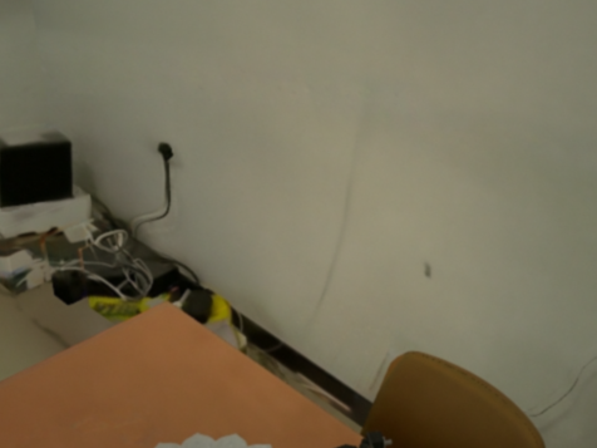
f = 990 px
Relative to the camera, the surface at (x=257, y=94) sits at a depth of 2.75 meters.
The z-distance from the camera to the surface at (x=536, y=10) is 1.95 meters.
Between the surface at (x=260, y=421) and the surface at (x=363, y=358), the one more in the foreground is the surface at (x=260, y=421).
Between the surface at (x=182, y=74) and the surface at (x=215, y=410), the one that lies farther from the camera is the surface at (x=182, y=74).
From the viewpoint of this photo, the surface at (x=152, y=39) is 3.06 meters away.
